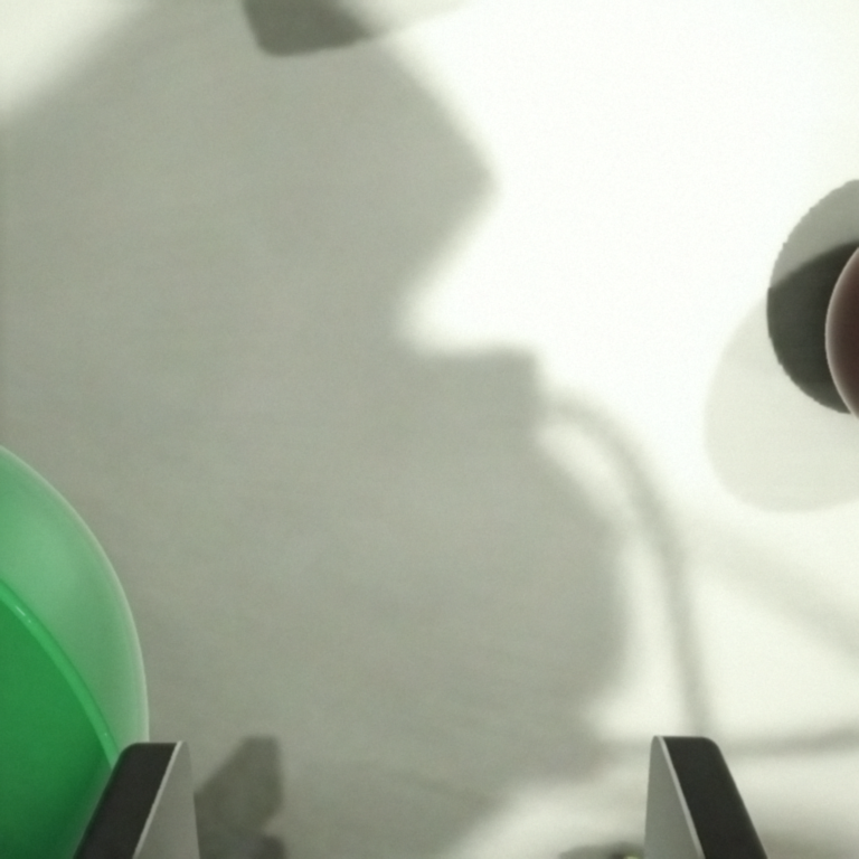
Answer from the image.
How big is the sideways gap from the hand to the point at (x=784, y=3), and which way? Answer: Right 0.073 m.
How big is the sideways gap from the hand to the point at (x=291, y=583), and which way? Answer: Left 0.033 m.
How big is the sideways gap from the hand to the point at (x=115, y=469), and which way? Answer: Left 0.072 m.
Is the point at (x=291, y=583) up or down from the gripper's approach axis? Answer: Down.
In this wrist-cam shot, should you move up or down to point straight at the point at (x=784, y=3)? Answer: Up.
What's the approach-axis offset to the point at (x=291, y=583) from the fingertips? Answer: 0.120 m.
